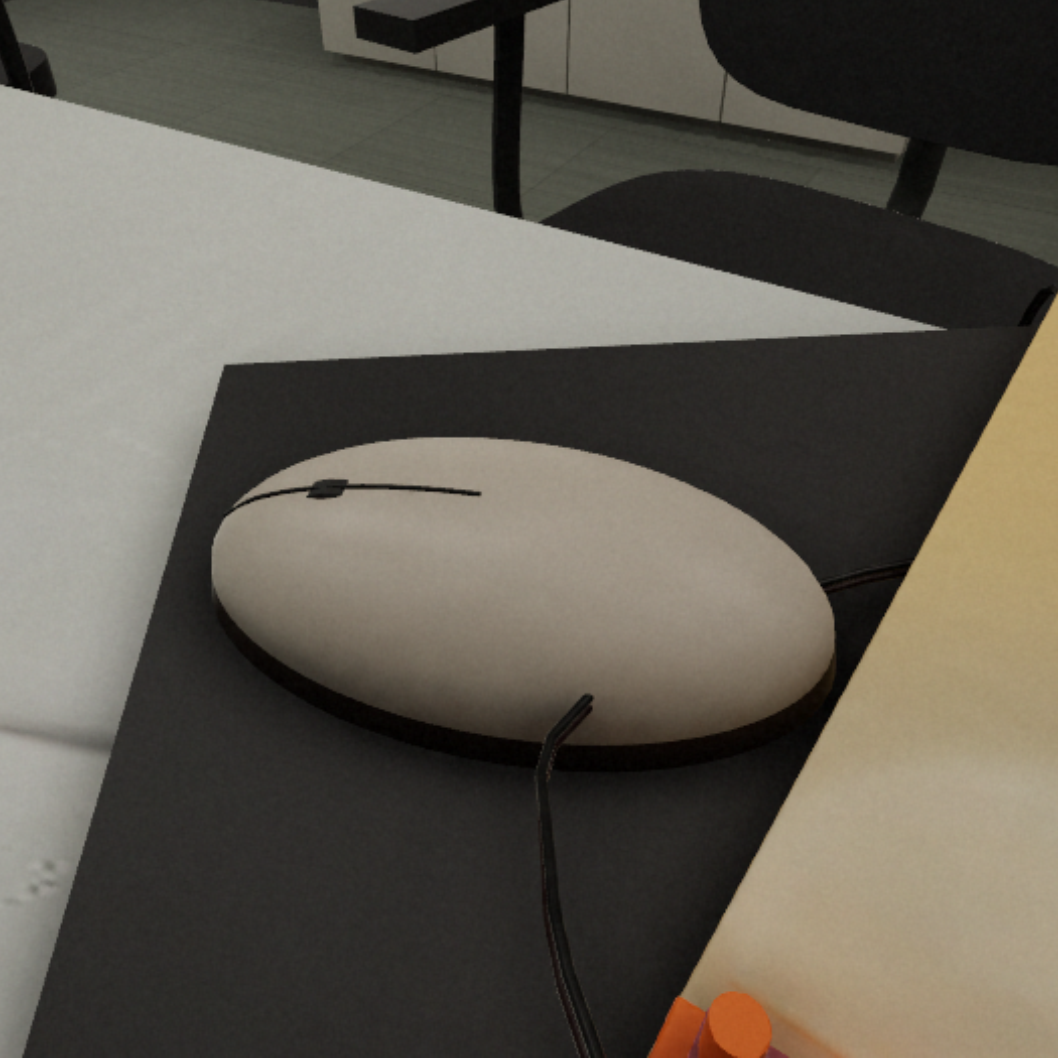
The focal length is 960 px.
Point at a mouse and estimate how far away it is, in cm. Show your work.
Position in the image: (440, 561)
Edges: (211, 565), (834, 643)
Size in the image = sqrt((834 - 211)^2 + (643 - 565)^2) = 628 px
True size: about 10.7 cm
Depth = focal length * true size / size in the image = 960 * 10.7 / 628 = 16.4 cm
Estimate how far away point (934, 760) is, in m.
0.136
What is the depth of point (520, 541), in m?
0.156
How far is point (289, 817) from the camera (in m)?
0.149
